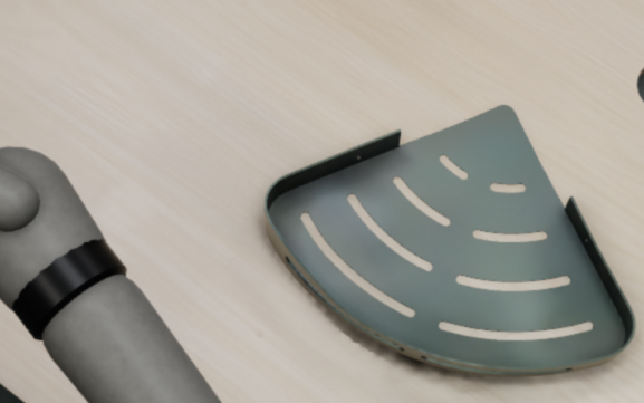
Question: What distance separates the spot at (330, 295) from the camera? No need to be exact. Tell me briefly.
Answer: 1.15 metres, roughly.

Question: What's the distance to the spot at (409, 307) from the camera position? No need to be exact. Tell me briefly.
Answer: The depth is 1.15 metres.

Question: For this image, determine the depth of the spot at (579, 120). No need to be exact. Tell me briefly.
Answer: 1.19 metres or so.

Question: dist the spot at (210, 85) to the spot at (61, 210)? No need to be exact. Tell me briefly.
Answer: Roughly 0.42 metres in a straight line.

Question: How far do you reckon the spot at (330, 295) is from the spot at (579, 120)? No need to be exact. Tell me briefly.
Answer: My estimate is 0.25 metres.

